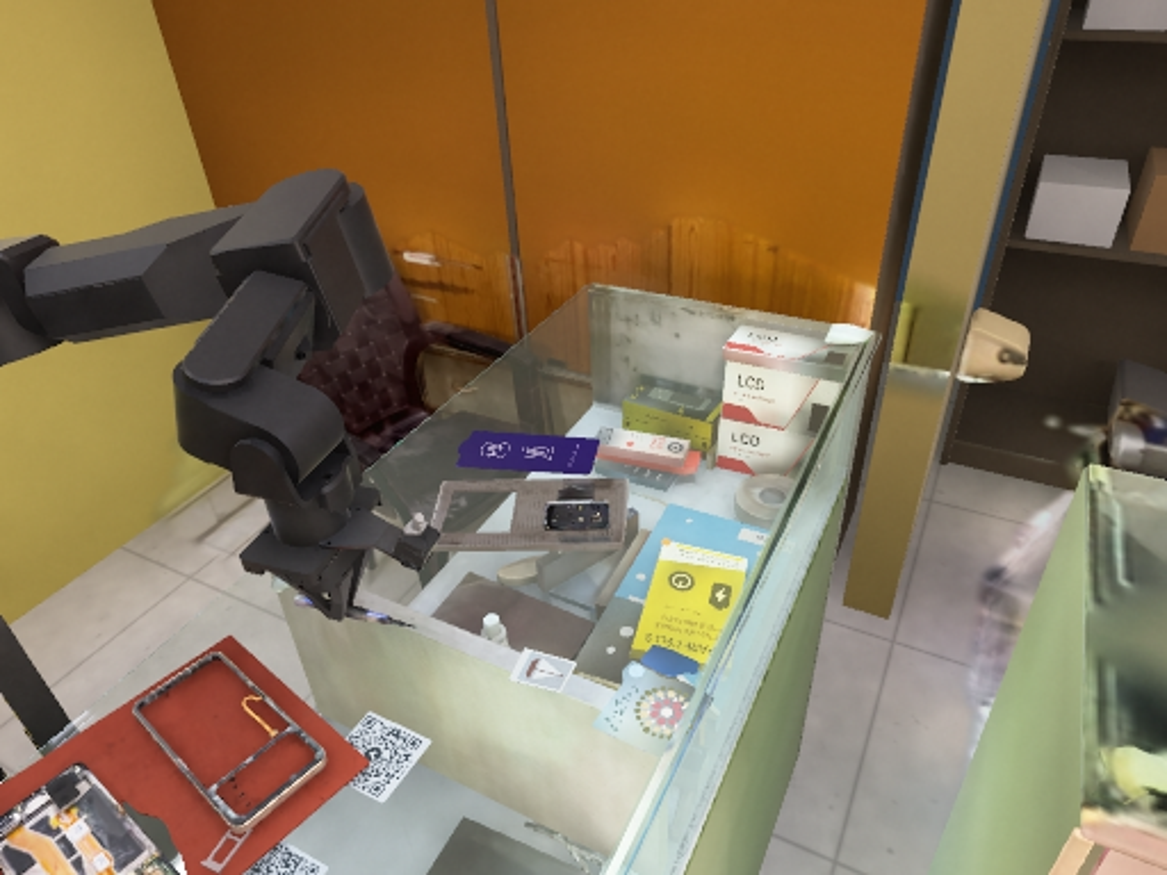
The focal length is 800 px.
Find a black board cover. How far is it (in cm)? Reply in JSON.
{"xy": [566, 509], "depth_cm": 82.9}
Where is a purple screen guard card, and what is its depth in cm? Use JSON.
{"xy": [575, 450], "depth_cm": 92.7}
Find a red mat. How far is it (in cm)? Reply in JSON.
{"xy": [165, 787], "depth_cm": 59.3}
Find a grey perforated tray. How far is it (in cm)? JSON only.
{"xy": [534, 509], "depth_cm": 83.3}
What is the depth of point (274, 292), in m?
0.632
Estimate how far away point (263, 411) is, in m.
0.547
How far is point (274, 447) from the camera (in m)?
0.543
